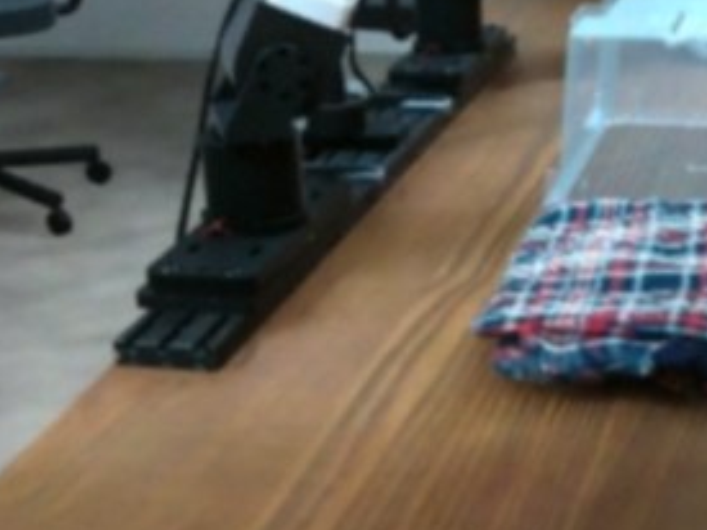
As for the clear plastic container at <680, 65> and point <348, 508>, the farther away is the clear plastic container at <680, 65>.
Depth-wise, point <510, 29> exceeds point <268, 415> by 34 inches.
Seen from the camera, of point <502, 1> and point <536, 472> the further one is point <502, 1>.
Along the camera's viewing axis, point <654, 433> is 31 inches out.
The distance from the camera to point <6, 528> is 30 inches.
